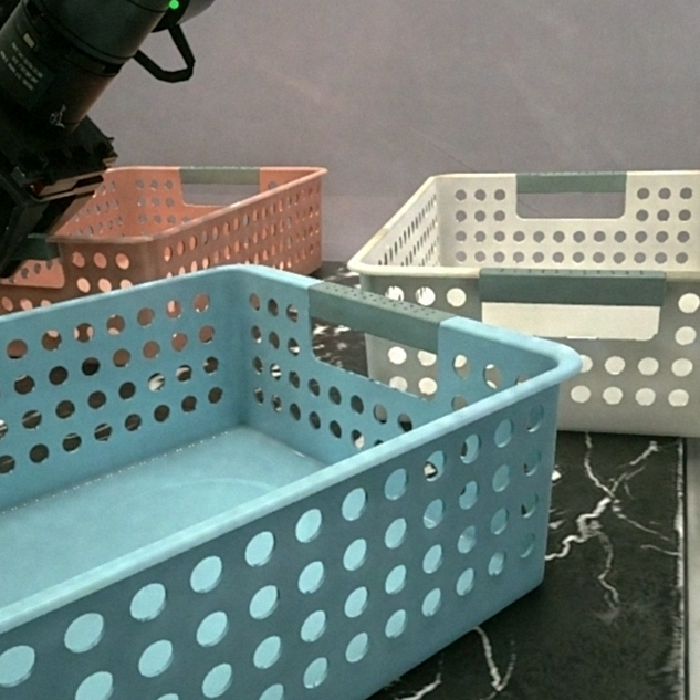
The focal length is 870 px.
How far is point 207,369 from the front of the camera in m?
0.53

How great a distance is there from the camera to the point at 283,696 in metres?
0.23

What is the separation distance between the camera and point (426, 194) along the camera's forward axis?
2.001 ft

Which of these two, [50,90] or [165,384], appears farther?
[50,90]

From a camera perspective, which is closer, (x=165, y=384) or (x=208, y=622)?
(x=208, y=622)

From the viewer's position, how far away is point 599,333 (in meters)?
0.55

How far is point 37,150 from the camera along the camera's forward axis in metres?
0.46

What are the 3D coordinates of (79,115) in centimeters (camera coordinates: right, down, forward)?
(-14.6, -12.6, 47.3)

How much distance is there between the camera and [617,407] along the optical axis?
40.6 cm

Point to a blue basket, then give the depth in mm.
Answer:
[184,680], 202 mm

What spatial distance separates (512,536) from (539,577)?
29mm

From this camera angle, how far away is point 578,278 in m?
0.38

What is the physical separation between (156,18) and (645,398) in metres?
0.32

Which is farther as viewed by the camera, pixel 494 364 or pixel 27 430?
pixel 27 430

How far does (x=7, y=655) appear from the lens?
11.02 inches

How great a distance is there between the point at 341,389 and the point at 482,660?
14.1cm

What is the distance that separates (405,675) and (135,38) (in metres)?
0.34

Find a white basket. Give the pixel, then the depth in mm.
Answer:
[683,347], 387 mm

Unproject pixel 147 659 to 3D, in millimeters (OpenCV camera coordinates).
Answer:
(-64, 98, 274)
